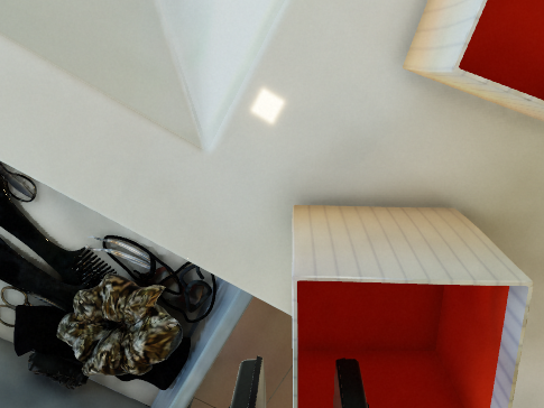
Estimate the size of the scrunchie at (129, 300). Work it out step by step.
Real size ~ 9.4 cm
Edges: (96, 286), (147, 372)
Size in the image = sqrt((147 - 96)**2 + (372 - 286)**2) = 100 px
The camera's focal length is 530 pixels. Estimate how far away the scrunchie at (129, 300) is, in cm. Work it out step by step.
Distance = focal length * real size / size in the image = 530 * 9.4 / 100 = 49.8 cm
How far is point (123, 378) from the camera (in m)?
0.549
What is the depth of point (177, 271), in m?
0.529
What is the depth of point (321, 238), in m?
0.187
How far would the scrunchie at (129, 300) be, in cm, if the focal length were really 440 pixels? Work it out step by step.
Distance = focal length * real size / size in the image = 440 * 9.4 / 100 = 41.4 cm
